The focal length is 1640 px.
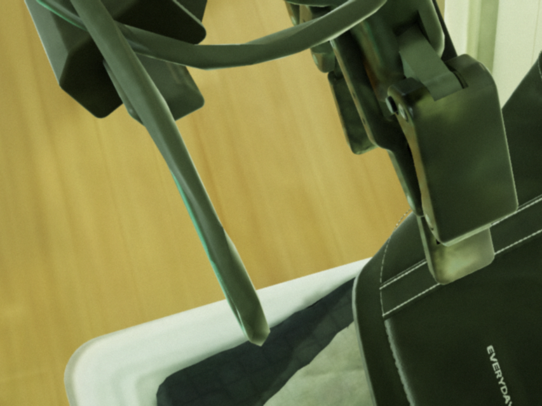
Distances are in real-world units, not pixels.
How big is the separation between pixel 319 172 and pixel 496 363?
63.6 centimetres

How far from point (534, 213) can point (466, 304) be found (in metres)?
0.101

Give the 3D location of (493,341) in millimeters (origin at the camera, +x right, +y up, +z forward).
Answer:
(175, -109, 1283)

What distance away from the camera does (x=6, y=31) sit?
6.694 ft

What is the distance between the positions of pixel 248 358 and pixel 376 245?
0.302 meters

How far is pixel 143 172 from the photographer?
189.7 cm

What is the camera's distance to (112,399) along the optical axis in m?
1.564

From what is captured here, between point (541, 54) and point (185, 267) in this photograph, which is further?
point (185, 267)

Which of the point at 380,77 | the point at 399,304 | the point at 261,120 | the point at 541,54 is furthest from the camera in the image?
the point at 261,120

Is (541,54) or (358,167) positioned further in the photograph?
(358,167)

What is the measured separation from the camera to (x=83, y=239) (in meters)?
1.845

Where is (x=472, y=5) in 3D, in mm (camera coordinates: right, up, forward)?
(180, 177, 1459)

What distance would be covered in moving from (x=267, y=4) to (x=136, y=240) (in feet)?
1.264

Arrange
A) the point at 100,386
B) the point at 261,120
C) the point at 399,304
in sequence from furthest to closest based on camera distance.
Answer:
the point at 261,120, the point at 100,386, the point at 399,304

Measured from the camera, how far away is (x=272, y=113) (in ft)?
6.368

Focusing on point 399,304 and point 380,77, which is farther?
point 399,304

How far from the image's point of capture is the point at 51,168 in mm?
1908

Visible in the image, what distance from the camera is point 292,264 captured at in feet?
5.939

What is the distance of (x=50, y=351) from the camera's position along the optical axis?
1.759 metres

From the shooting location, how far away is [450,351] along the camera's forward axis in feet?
4.334

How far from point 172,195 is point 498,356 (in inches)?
26.59

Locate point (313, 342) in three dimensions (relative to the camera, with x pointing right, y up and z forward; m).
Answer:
(0.041, -0.135, 1.574)

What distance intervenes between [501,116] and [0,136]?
1.516 metres
